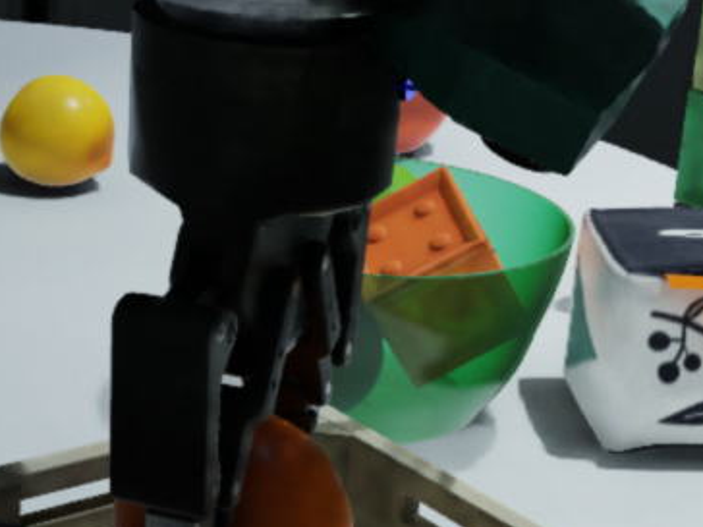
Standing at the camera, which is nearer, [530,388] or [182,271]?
[182,271]

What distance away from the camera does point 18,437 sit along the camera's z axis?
820 mm

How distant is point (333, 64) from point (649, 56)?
3.21 inches

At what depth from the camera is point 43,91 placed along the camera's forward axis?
42.76 inches

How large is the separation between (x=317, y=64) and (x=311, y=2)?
20 mm

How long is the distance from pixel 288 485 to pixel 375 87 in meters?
0.118

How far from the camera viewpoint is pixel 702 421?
2.793 ft

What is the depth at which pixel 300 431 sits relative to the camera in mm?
631

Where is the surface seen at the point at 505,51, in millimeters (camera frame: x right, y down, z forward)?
(37, -51, 517)

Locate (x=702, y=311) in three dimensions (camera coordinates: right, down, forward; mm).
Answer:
(135, 19, 837)

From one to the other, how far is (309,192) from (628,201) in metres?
0.628

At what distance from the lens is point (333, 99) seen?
561 millimetres

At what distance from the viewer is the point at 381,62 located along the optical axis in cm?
56.8

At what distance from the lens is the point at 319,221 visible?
626mm

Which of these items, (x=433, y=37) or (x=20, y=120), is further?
(x=20, y=120)

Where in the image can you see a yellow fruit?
(70,151)

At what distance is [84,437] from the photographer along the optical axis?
82.5 cm

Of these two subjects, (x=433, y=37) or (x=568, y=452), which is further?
(x=568, y=452)
